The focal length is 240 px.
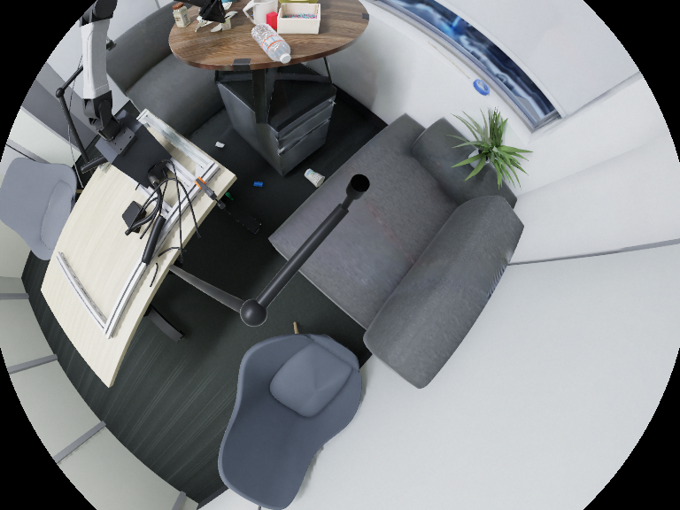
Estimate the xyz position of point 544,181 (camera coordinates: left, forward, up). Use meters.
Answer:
(-1.136, 0.972, 0.407)

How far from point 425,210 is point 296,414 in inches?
51.58

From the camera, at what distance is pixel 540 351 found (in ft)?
1.592

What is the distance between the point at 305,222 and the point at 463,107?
1066 mm

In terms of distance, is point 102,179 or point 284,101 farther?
point 284,101

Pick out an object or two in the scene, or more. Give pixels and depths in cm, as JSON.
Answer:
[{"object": "gray chair", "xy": [319, 370], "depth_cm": 112.0}, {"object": "wooden box", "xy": [307, 23], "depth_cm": 50.2}, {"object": "pot plant", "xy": [482, 156], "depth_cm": 100.8}, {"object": "plastic water bottle", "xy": [268, 43], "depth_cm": 46.1}]

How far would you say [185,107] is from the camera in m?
1.161

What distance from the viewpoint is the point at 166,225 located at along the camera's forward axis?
0.639m

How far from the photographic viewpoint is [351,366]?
1.162 metres

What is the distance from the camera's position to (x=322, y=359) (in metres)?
1.137

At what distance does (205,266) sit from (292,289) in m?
0.584

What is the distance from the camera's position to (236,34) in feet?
1.663

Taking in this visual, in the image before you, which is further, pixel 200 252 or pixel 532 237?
pixel 200 252

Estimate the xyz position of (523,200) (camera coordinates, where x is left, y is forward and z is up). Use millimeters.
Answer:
(-1072, 1110, 318)

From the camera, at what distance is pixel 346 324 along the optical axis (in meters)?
1.494

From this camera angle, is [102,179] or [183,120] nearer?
[102,179]

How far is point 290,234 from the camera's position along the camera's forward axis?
114.0 centimetres

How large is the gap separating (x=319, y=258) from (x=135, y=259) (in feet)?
2.618
